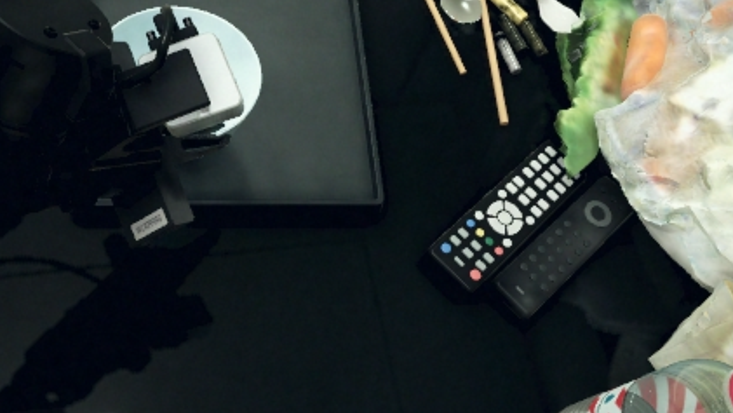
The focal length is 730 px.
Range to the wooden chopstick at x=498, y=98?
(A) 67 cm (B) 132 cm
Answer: (A)
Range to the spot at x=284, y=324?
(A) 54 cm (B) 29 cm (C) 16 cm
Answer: (A)
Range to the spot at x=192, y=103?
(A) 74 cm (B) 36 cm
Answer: (B)
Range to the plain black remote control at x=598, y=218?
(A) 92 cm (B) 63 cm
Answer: (B)
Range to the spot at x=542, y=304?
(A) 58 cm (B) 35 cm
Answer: (A)
